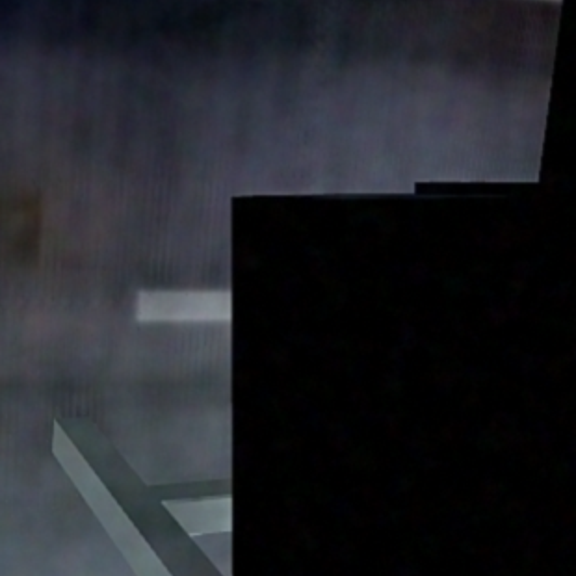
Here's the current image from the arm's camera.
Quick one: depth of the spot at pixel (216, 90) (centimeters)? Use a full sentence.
From the lens, the spot at pixel (216, 90) is about 85.6 centimeters away.
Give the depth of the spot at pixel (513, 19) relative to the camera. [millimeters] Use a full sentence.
Measured from the camera, the spot at pixel (513, 19) is 978 millimeters away.
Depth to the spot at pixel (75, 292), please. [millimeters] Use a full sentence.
Seen from the camera, the spot at pixel (75, 292) lies at a depth of 837 millimeters.
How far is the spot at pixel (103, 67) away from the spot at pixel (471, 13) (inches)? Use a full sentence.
The segment joining the spot at pixel (103, 67) and the spot at pixel (471, 13) has a length of 14.3 inches.
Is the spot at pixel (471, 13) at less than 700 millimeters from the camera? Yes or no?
No.
